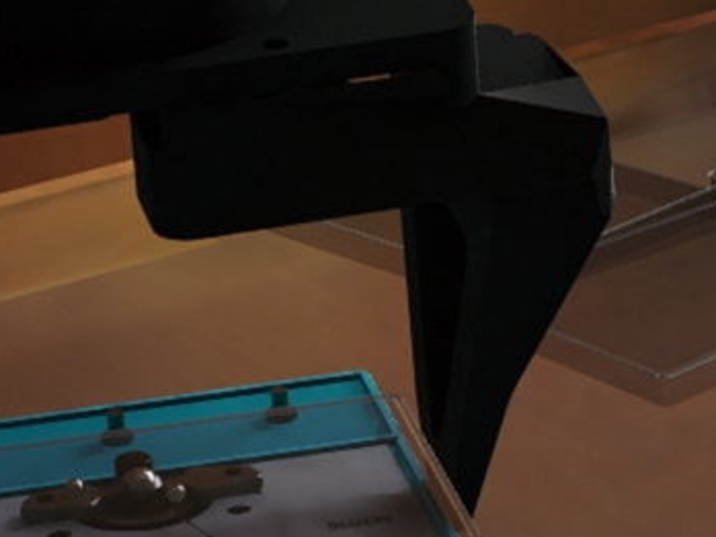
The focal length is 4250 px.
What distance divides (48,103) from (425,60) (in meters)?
0.057

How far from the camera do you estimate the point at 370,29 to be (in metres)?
0.633

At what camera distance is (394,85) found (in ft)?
2.077

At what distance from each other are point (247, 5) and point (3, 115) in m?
0.041

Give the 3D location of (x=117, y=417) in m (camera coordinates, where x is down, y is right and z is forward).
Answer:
(0.026, -0.042, 0.736)

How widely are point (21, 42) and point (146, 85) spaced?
0.020 m

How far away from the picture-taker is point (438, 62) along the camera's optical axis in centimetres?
63.3

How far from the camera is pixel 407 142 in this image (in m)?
0.640

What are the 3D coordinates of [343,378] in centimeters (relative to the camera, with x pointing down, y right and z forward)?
(2.0, -0.3, 75.7)

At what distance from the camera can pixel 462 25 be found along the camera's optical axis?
63.3 centimetres

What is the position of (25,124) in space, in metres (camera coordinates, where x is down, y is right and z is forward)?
(-0.021, -0.049, 0.622)

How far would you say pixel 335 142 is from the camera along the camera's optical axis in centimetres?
63.6

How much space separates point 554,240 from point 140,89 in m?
0.072

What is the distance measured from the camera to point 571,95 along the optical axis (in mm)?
650

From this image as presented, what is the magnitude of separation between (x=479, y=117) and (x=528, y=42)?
0.043 metres

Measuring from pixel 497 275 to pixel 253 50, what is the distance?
56 mm

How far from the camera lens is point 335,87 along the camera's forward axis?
2.065 feet

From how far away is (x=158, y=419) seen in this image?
74.7cm
